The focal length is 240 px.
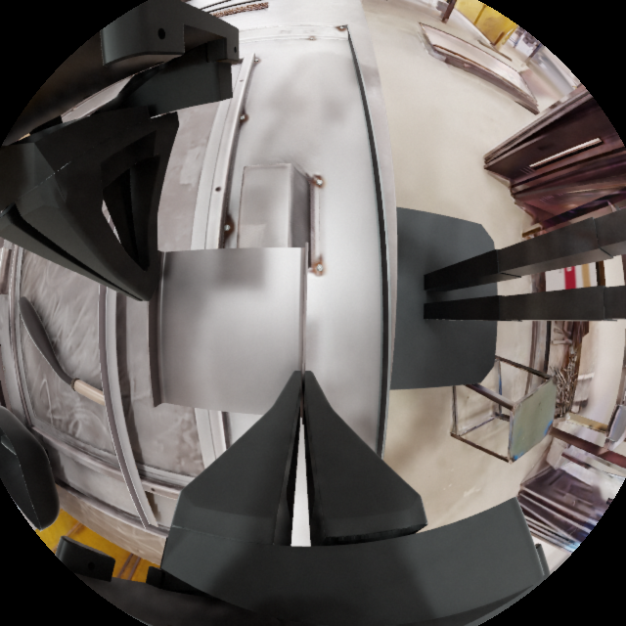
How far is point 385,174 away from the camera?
0.809 feet

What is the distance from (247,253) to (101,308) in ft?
0.774

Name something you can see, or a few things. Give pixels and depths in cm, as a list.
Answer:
- stool (524, 425): 55.8 cm
- long silver metal strip (118, 423): 21.4 cm
- black welding torch (44, 348): 20.4 cm

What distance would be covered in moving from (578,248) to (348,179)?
0.344m

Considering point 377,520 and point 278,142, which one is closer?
point 377,520

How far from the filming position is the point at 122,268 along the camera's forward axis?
69 millimetres

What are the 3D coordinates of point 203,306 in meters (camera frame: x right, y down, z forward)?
(-0.053, -0.003, 0.110)

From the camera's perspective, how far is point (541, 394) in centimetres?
56.1

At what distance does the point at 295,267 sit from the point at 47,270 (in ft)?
1.515

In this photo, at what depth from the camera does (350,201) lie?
240 millimetres

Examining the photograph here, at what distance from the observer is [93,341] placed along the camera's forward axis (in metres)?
0.234

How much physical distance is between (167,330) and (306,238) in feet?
0.530

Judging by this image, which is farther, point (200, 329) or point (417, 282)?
point (417, 282)

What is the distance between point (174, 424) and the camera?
0.236 meters

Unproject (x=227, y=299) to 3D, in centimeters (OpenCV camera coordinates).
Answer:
(-4.0, -0.6, 11.0)

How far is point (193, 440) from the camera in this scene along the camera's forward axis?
0.236 m

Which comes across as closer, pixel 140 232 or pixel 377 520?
pixel 377 520

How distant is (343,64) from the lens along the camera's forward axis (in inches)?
9.59
